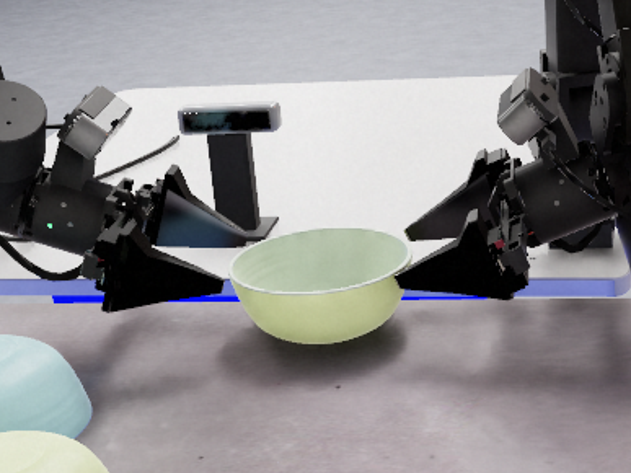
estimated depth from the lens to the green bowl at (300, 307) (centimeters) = 102
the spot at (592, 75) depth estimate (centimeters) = 113
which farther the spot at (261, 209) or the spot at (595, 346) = spot at (261, 209)
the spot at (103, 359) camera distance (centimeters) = 109
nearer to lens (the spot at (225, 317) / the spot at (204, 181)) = spot at (225, 317)
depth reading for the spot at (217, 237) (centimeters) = 113
